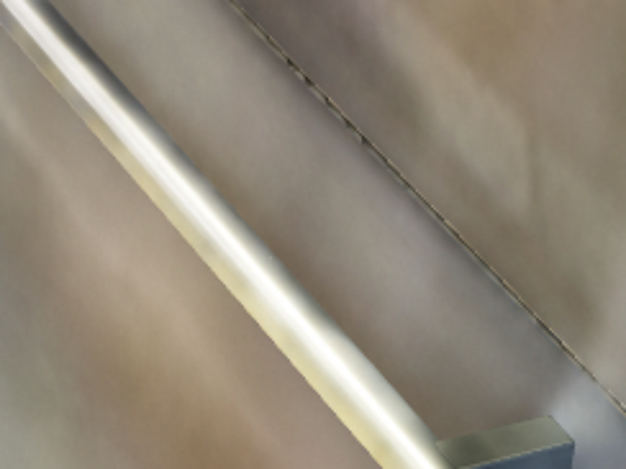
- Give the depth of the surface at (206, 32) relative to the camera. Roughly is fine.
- 93 centimeters
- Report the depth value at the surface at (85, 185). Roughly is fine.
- 101 centimeters
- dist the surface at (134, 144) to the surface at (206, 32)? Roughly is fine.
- 5 centimeters
